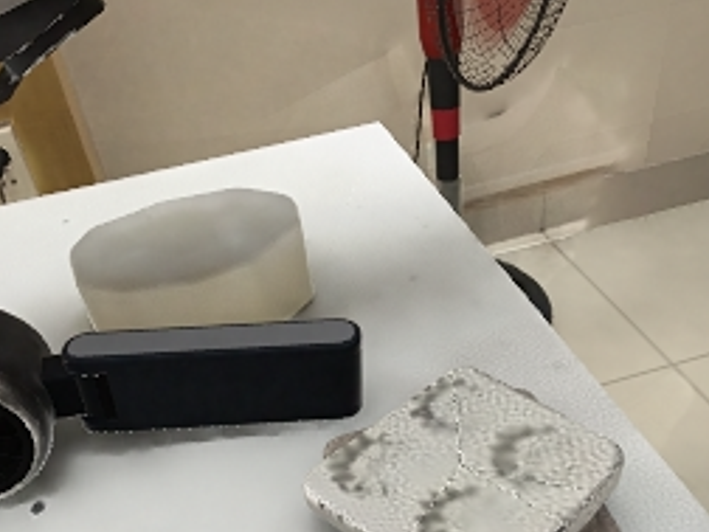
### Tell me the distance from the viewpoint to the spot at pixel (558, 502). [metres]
0.220 m

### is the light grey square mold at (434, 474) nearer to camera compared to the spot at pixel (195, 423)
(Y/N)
Y

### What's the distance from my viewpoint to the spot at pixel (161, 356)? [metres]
0.271 m

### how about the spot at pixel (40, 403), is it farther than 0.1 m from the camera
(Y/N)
Y

